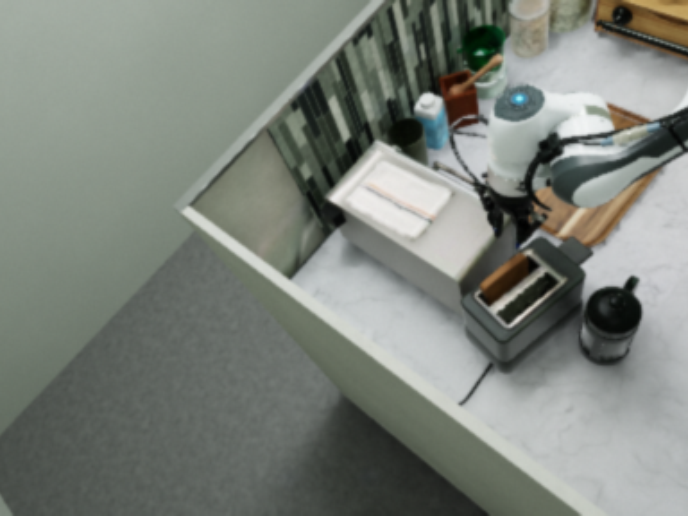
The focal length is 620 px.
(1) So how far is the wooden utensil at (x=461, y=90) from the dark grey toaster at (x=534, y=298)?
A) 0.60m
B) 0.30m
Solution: A
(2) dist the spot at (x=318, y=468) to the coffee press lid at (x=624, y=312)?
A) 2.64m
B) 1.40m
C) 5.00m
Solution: B
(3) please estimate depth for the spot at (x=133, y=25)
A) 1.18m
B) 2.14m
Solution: B
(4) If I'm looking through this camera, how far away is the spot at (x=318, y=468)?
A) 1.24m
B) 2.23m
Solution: B
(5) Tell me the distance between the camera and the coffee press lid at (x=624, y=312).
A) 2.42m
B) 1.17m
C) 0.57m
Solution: B
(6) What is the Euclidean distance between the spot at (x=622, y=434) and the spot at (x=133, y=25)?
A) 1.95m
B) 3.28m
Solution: A
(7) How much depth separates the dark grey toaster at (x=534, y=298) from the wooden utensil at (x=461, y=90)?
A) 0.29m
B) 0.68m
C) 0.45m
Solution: A
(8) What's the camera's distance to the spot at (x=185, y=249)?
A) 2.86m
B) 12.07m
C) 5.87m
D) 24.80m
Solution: A
